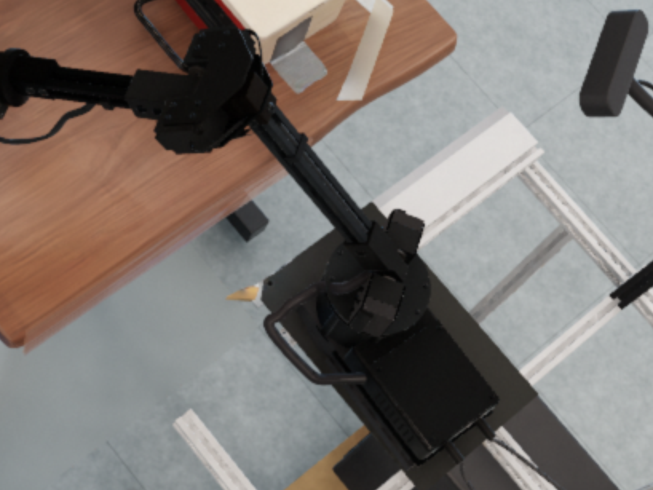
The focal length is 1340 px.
| the spot at (371, 63)/the spot at (300, 482) closer to camera | spot at (371, 63) |
| the spot at (487, 358) z-depth (meters) | 1.34 |
| proximity winner the spot at (612, 26) vs the spot at (431, 348) | spot at (612, 26) |
| measured depth of the spot at (407, 468) (meters) | 1.27 |
| the spot at (363, 232) depth value (meters) | 1.15 |
